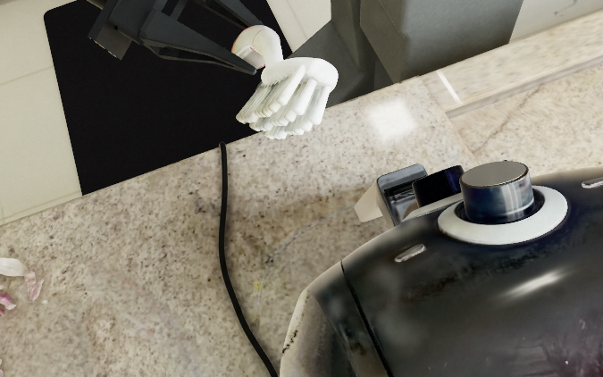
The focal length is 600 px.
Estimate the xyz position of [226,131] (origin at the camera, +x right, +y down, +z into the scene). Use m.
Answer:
(-0.219, -0.164, 1.722)

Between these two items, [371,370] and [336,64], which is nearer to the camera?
[371,370]

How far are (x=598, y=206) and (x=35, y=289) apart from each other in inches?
19.52

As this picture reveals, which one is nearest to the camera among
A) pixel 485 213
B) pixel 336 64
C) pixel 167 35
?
pixel 485 213

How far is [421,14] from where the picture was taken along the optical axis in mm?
760

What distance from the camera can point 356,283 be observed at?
0.962 feet

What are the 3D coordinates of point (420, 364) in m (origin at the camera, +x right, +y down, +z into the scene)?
(0.048, 0.071, 0.246)

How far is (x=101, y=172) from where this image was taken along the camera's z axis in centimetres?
168.1

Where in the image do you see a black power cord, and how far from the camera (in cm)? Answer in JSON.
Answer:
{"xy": [222, 209], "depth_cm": 59.5}

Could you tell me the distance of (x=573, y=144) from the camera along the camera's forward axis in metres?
0.64

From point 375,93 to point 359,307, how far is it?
41.3 centimetres

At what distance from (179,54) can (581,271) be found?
0.962 feet

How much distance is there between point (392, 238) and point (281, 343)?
0.815 feet

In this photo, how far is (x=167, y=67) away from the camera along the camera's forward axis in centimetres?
185.9

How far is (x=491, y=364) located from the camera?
0.24 metres

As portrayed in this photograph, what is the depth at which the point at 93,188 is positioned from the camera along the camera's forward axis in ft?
5.44

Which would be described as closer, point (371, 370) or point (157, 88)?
point (371, 370)

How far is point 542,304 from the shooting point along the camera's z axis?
9.90 inches
